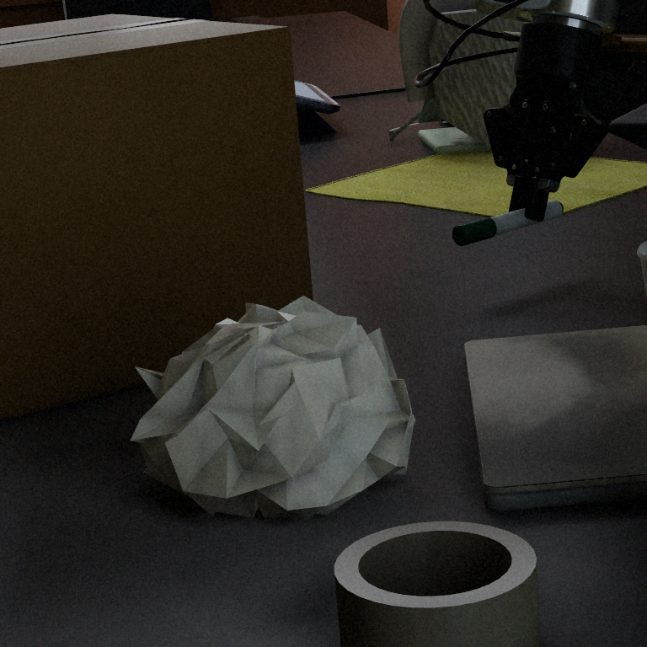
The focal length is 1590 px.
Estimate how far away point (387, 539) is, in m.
0.815
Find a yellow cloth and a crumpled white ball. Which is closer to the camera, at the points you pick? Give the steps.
Yellow cloth: pixel (459, 184), depth ≈ 190.4 cm
Crumpled white ball: pixel (313, 398), depth ≈ 93.7 cm
Depths: 93.7 < 190.4
Answer: crumpled white ball
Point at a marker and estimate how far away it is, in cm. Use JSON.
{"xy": [507, 224], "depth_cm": 143.5}
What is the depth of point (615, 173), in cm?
189.2
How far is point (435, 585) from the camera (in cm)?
82.9
